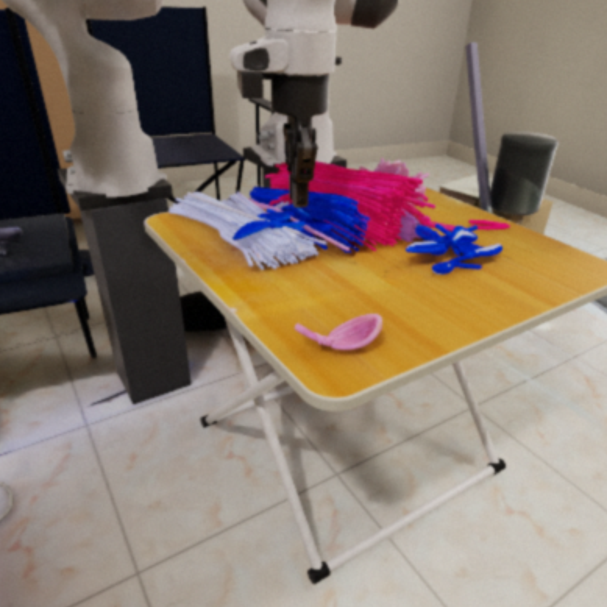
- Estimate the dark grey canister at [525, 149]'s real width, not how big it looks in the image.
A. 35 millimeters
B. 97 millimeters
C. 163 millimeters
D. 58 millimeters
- C.
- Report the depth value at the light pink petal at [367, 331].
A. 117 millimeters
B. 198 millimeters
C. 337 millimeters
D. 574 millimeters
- D.
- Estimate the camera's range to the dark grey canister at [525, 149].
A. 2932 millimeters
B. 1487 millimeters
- B.
